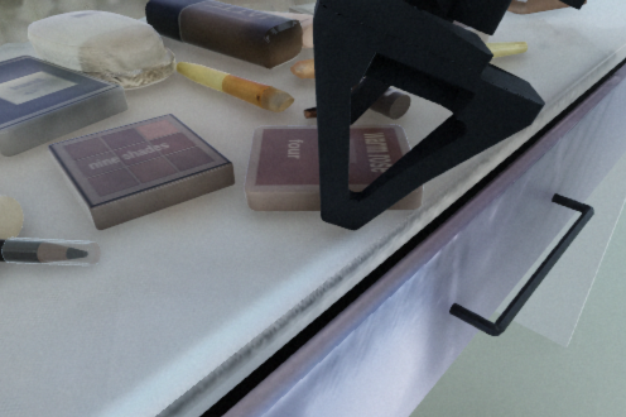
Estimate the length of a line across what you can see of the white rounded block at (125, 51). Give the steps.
Real span ≈ 8.9 cm
Edge pixels: (37, 20), (175, 70)
Apparent span = √((175 - 37)² + (70 - 20)²) = 147 px
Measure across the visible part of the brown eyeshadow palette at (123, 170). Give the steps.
Real span ≈ 5.8 cm
Edge pixels: (69, 189), (209, 142)
Apparent span = √((209 - 69)² + (189 - 142)²) = 148 px
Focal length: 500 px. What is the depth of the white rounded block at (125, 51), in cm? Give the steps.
Depth = focal length × real span / apparent span = 500 × 8.9 / 147 = 30.3 cm
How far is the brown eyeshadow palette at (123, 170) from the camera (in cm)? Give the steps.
Depth = focal length × real span / apparent span = 500 × 5.8 / 148 = 19.6 cm
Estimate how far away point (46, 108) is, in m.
0.247
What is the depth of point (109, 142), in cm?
22.4
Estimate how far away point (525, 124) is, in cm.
14.1
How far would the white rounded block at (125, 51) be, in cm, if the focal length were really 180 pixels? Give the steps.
Depth = focal length × real span / apparent span = 180 × 8.9 / 147 = 10.9 cm
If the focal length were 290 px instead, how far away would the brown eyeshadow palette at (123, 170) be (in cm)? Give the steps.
Depth = focal length × real span / apparent span = 290 × 5.8 / 148 = 11.4 cm
